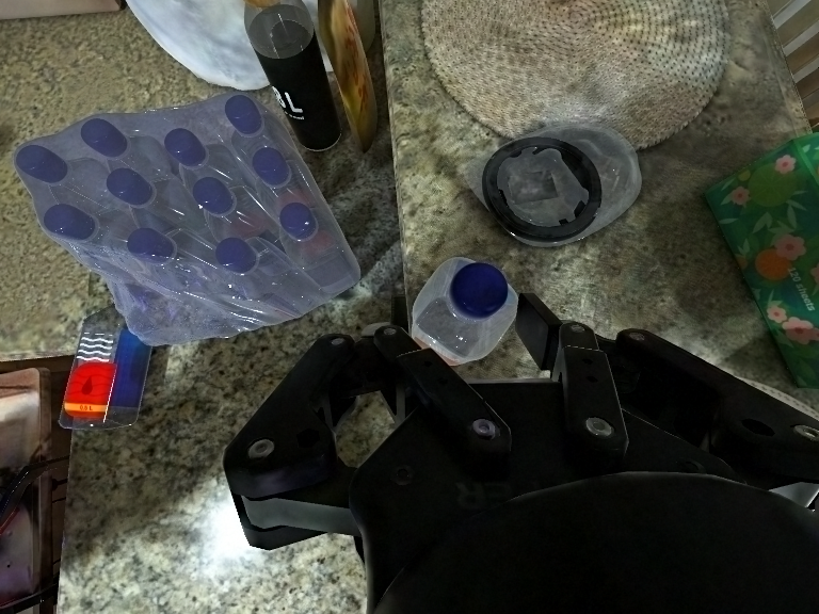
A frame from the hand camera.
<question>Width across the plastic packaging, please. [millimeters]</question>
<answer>around 133 mm</answer>
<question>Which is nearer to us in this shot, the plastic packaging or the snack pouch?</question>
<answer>the plastic packaging</answer>
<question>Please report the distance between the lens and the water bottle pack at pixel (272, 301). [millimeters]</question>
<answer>around 365 mm</answer>
